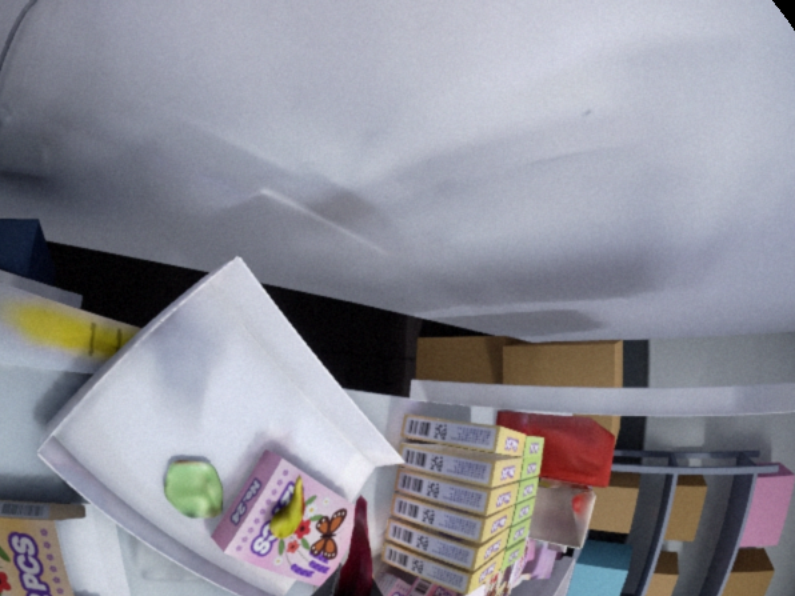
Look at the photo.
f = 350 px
Query: In order to align with the white tray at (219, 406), should the arm translate left or right? Use a full sentence.
Result: Horizontally, the white tray is offset from the gripper to the left.
Query: How should I move — left/right, up/down — so the gripper aims at the yellow box at (492, 443), in inches? A rough figure will do. Use a full sentence.
Result: In the plane normal to the approach direction, the tool must move to align with the yellow box at (492, 443) by 4 inches right and 0 inches up.
Query: To get my fingers lined up with the yellow-green teardrop trinket at (279, 526), which way and how far do I move sideways, in inches? A rough figure will do. Use a full sentence.
Result: The lateral shift required before the jaws line up with the yellow-green teardrop trinket at (279, 526) is 2 inches left.
